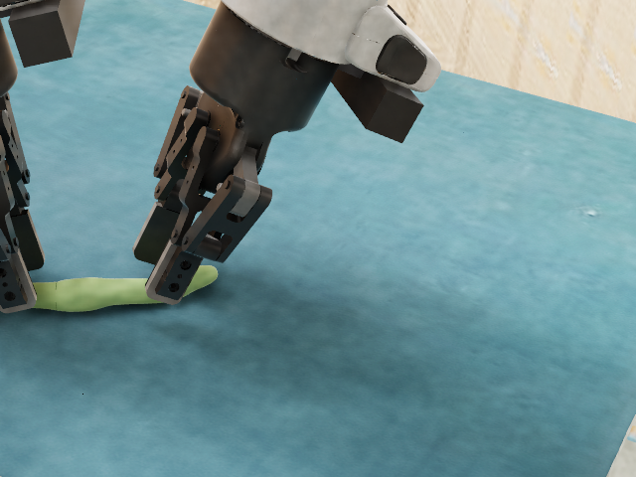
pixel (585, 421) compared to pixel (247, 247), nearer:
Pixel (585, 421).
pixel (264, 142) compared to pixel (490, 245), nearer:
Pixel (264, 142).
pixel (270, 59) compared to pixel (374, 233), nearer:
Pixel (270, 59).
pixel (247, 247) / pixel (490, 245) distance:
0.17 m.
Euclidean distance pixel (270, 59) to pixel (374, 233):
0.23 m.
pixel (404, 326) range from camera:
0.78 m.
range pixel (585, 421) to pixel (404, 326):
0.13 m.
